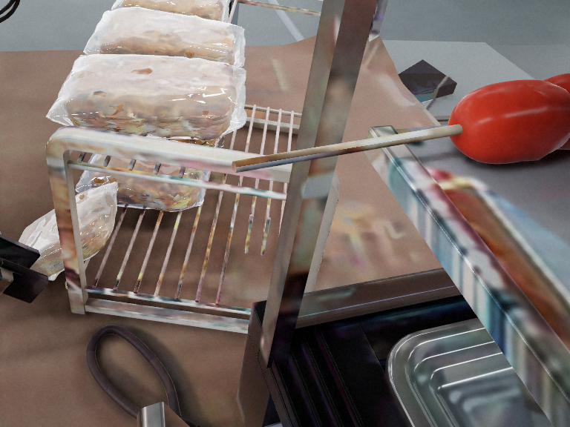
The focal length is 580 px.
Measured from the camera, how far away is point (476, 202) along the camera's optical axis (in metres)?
0.220

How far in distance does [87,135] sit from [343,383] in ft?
0.703

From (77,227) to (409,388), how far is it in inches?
10.03

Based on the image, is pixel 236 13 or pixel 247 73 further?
pixel 236 13

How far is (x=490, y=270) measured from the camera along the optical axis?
191mm

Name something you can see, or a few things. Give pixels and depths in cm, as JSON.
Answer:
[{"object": "dark cord", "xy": [173, 402], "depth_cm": 41.7}, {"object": "wire rack", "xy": [79, 296], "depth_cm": 46.3}, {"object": "red skewered food", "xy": [492, 121], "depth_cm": 21.9}]

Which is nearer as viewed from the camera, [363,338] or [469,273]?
[469,273]

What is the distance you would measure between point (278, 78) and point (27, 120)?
1.085 ft

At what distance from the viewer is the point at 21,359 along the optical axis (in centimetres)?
44.1

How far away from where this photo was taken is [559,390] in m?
0.162

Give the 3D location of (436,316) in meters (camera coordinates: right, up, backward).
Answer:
(0.100, -0.068, -0.383)

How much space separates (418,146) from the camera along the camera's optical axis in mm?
243

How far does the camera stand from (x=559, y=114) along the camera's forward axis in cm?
22.8

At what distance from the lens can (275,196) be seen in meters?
0.385

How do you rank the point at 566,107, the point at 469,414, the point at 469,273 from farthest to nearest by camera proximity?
the point at 469,414
the point at 566,107
the point at 469,273

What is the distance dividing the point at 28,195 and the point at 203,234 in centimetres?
17.7

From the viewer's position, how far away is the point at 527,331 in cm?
17.4

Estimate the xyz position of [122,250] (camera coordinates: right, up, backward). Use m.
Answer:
(-0.150, -0.035, -0.535)
